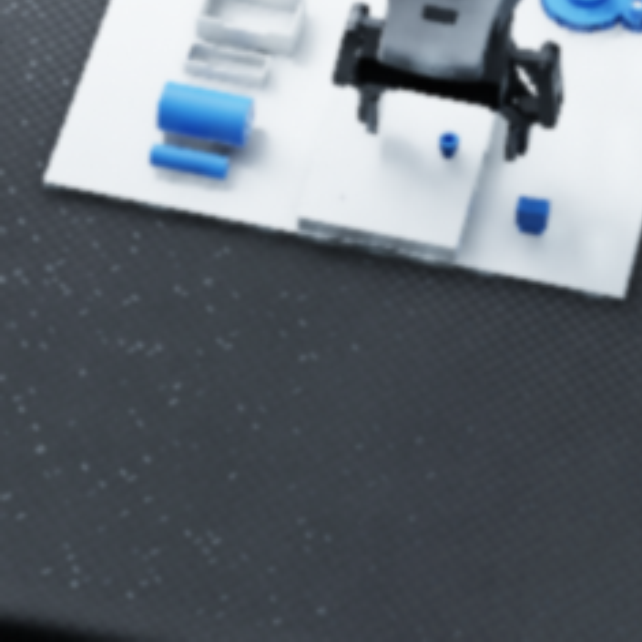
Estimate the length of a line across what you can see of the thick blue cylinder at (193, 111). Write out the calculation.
Actual size ≈ 6.3 cm
Edges: (158, 104), (253, 124)
Size in the image = sqrt((253 - 158)^2 + (124 - 104)^2) = 97 px
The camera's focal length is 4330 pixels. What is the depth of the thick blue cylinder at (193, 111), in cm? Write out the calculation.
Depth = focal length * actual size / size in the image = 4330 * 6.3 / 97 = 281.2 cm
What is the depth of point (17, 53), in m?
2.880
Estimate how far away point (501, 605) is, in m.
2.644
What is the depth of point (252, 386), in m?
2.728
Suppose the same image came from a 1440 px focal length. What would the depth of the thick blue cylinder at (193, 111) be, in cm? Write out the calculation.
Depth = focal length * actual size / size in the image = 1440 * 6.3 / 97 = 93.5 cm
